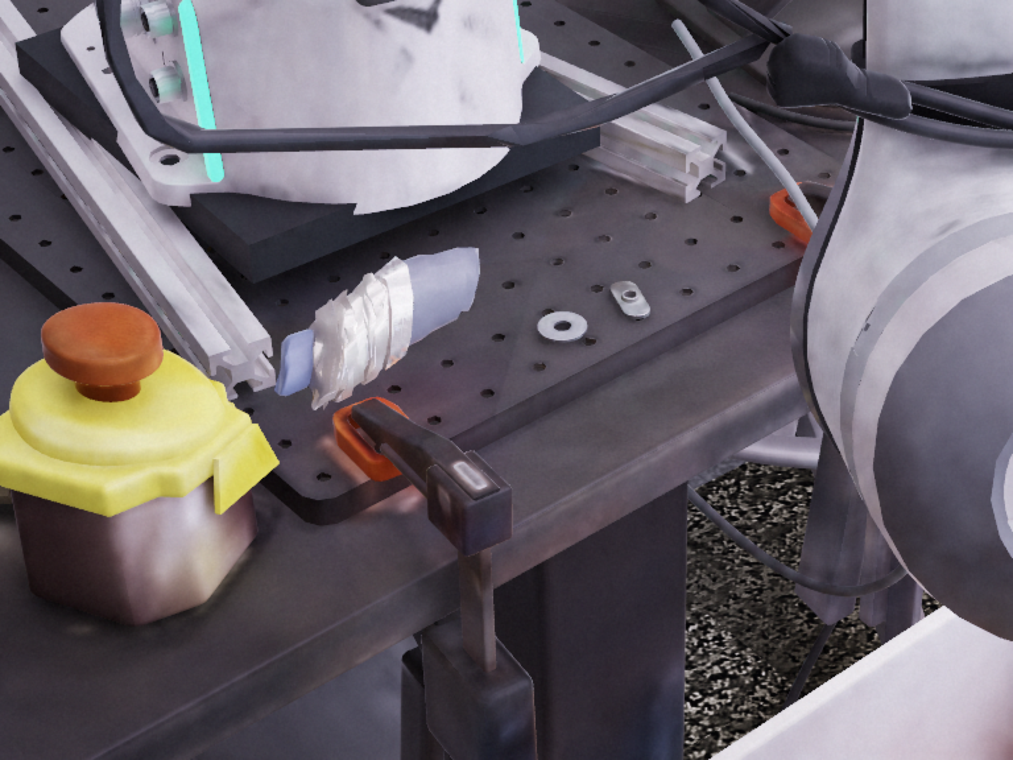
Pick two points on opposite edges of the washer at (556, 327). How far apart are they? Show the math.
Physical size ≈ 2.0 cm
Edges: (537, 327), (586, 327)
Apparent size = 586 − 537 = 49 px
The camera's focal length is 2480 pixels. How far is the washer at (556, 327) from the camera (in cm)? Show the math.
Depth = focal length × physical size ÷ apparent size = 2480 × 2.0 ÷ 49 = 101.2 cm
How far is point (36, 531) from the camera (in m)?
0.856
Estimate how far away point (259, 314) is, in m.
0.991
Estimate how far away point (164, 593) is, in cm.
86.2
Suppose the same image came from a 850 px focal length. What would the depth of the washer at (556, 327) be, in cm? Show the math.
Depth = focal length × physical size ÷ apparent size = 850 × 2.0 ÷ 49 = 34.7 cm
